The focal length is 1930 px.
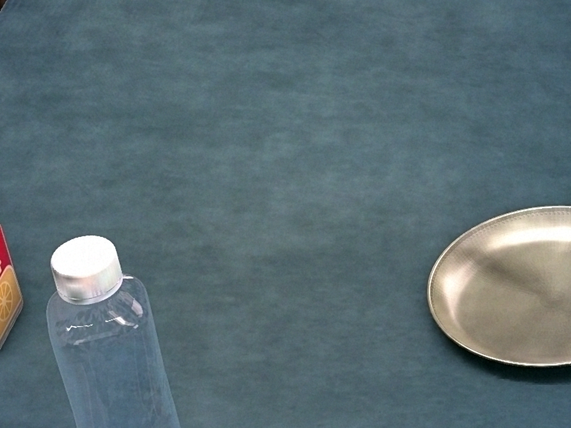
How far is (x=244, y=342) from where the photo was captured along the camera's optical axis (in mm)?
1094

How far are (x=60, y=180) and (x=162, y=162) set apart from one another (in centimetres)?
6.7

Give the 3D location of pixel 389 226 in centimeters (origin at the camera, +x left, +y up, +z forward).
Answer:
(-6.2, -0.7, 116.1)

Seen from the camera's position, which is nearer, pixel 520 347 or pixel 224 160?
pixel 520 347

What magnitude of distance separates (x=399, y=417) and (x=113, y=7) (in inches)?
20.00

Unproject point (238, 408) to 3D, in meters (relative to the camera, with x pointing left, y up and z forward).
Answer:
(0.026, -0.106, 1.051)

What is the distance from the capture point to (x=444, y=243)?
113.9 centimetres

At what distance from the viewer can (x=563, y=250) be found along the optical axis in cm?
111.5

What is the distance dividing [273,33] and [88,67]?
132 mm

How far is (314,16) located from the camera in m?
1.368

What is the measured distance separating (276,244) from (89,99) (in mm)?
229

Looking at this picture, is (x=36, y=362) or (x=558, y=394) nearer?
(x=558, y=394)

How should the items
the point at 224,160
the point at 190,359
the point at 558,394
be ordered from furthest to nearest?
the point at 224,160, the point at 190,359, the point at 558,394

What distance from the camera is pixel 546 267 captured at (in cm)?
110.5

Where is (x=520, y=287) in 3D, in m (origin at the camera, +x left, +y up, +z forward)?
(-0.133, -0.042, 1.095)

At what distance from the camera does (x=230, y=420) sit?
1044 millimetres

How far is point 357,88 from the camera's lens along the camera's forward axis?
1.286 m

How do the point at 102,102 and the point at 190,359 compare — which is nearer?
the point at 190,359

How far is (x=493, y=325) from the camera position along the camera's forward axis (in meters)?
1.073

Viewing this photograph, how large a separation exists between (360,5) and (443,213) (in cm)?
25.8

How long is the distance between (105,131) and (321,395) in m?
0.318

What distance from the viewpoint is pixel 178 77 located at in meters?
1.330

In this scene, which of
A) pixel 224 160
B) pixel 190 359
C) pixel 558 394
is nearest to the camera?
pixel 558 394
